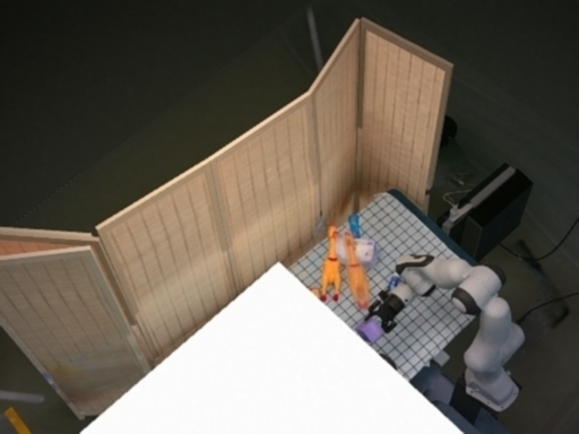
Question: how much deeper in the frame is the orange rubber chicken located at column 333, row 276 than the surface at column 389, row 359
1) 0.84m
2) 0.56m
3) 1.25m
Answer: 1) 0.84m

Question: How far is it from the orange rubber chicken located at column 333, row 276 over to the purple cube located at column 370, row 336?
1) 0.90m
2) 0.44m
Answer: 2) 0.44m

Question: Which would the camera see as farther away: the purple cube located at column 370, row 336 or the surface at column 413, row 217?
1) the surface at column 413, row 217
2) the purple cube located at column 370, row 336
Answer: 1) the surface at column 413, row 217

Question: Range to the surface at column 382, row 276?
1) 0.83m
2) 0.38m
3) 1.82m
4) 3.97m
Answer: 4) 3.97m

Question: what is distance between the surface at column 500, row 404 and the surface at column 389, row 359
1) 0.79m
2) 0.45m
3) 0.26m
Answer: 1) 0.79m

Question: Estimate how far the surface at column 382, row 276 lies from the surface at column 413, row 217 in the physical scene.
1) 0.33m
2) 0.52m
Answer: 1) 0.33m

Question: Could you estimate how far the surface at column 381, row 285 is from the camera?
1) 3.95m
2) 15.38m
3) 7.79m
Answer: 1) 3.95m

Question: Can you tell how far the surface at column 355, row 242 is from the camera?
1) 8.17m
2) 3.97m
Answer: 2) 3.97m

